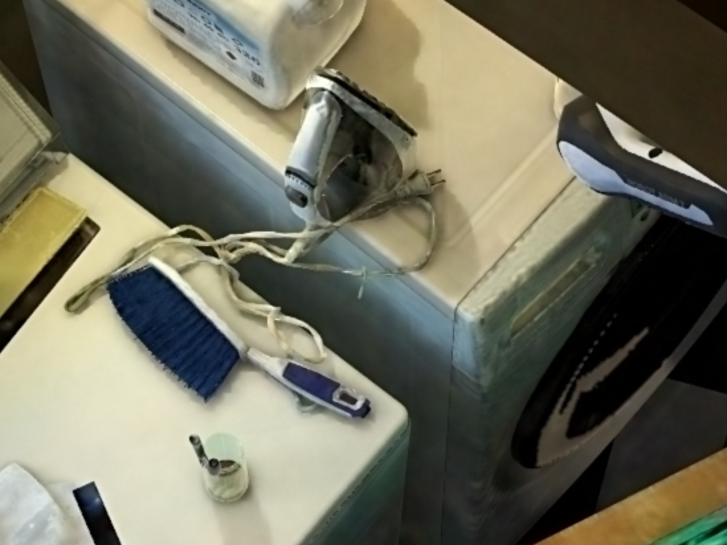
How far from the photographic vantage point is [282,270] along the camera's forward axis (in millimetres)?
3059

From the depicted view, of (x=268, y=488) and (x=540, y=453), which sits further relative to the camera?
(x=540, y=453)

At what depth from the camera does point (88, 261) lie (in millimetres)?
2845

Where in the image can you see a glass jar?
(232, 462)

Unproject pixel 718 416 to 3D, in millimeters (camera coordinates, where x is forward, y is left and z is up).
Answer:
(3775, -516, -209)

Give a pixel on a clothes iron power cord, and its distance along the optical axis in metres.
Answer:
[433, 242], 2.754 metres

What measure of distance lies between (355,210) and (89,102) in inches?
19.31

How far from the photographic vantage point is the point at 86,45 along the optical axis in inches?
115.76

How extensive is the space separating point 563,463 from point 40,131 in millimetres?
976

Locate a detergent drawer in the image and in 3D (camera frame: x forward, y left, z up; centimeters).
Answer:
(551, 259), at (276.7, -20.0, 1.3)

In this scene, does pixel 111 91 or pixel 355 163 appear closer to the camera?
pixel 355 163

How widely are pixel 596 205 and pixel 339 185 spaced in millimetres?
278

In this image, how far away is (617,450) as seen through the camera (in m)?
3.755

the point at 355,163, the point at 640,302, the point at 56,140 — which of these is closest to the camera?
the point at 355,163

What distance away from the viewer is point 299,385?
276.4 cm

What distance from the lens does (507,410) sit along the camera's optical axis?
9.801ft

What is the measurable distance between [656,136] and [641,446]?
249.9cm

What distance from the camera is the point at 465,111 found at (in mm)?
2830

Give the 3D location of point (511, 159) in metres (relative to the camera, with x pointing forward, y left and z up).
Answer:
(2.806, -0.160, 0.122)

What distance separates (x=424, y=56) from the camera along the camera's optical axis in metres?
2.858
